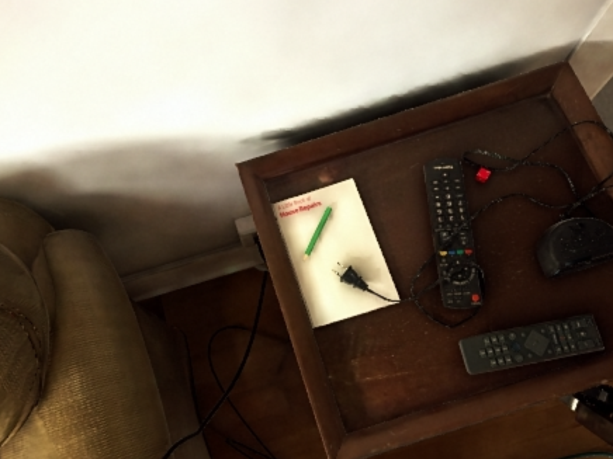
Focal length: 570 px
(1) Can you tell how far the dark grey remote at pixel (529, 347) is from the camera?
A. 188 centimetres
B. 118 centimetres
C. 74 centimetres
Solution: C
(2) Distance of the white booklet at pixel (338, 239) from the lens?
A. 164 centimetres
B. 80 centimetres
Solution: B
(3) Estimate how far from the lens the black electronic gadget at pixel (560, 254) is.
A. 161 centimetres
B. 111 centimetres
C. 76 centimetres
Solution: C
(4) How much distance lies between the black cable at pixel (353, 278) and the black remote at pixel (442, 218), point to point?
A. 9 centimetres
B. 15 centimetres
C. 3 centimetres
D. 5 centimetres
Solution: B
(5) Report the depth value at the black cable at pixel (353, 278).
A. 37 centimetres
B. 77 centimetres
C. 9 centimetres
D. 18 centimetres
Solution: B
